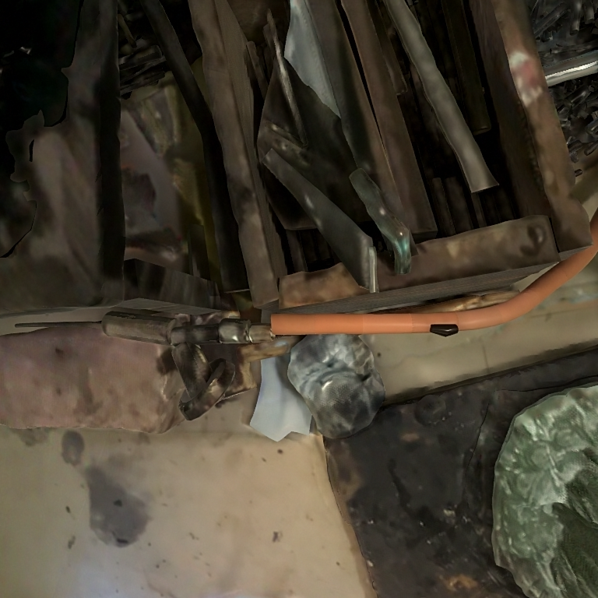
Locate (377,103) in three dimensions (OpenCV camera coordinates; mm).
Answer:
(61, -151, 348)

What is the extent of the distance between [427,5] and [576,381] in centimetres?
37.3

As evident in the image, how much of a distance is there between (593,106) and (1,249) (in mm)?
544

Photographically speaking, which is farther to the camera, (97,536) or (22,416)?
(97,536)

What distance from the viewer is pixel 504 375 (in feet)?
1.386

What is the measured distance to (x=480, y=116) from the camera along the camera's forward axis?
0.372 meters

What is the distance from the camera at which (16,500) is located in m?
0.567

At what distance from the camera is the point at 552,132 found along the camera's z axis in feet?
1.048

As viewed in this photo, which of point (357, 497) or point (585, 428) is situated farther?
point (357, 497)

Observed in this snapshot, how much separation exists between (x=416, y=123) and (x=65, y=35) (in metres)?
0.289

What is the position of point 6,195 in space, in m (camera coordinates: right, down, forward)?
(-0.194, -0.068, 0.298)

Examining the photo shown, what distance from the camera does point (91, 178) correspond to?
0.947 ft

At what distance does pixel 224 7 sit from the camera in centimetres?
41.8

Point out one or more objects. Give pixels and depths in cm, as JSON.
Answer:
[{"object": "dark flat bar", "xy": [361, 260], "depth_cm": 32.0}, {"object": "long grey bar", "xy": [403, 18], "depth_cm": 36.5}, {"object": "dark brown bar", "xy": [456, 22], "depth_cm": 38.1}]

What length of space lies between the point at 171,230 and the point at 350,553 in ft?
1.368

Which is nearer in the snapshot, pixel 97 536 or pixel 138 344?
pixel 138 344

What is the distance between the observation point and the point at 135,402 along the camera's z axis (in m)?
0.449

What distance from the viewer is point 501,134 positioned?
1.237ft
